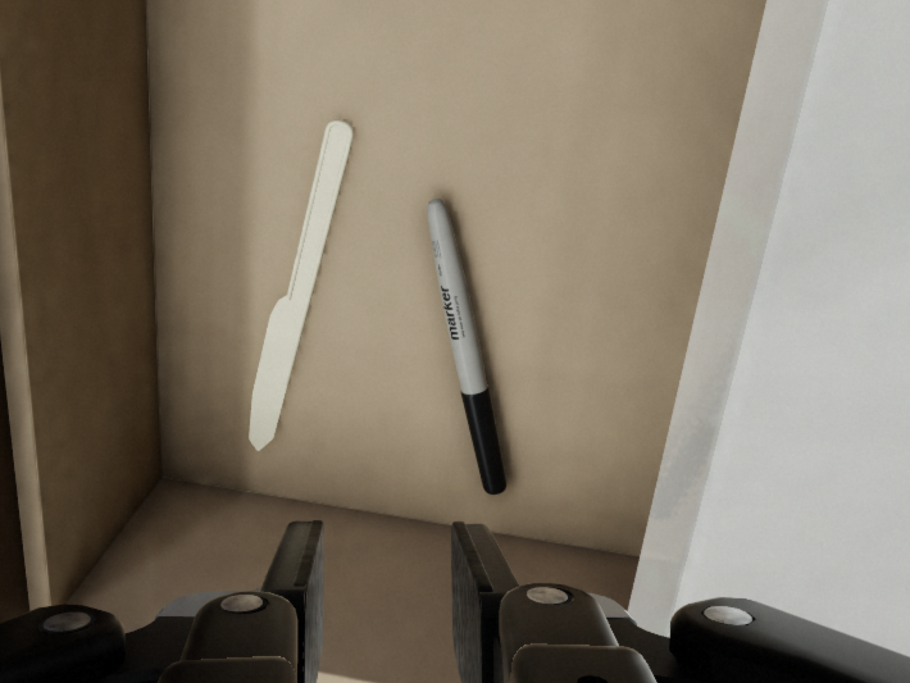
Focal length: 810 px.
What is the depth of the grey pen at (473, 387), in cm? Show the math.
Real size ≈ 13.6 cm
Edges: (433, 198), (497, 494)
Size in pixels = √((497 - 433)² + (494 - 198)²) = 303 px
Depth = focal length × real size / size in pixels = 810 × 13.6 / 303 = 36.4 cm
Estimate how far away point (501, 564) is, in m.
0.114
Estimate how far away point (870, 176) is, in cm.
14.1
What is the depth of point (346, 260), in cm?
35.0
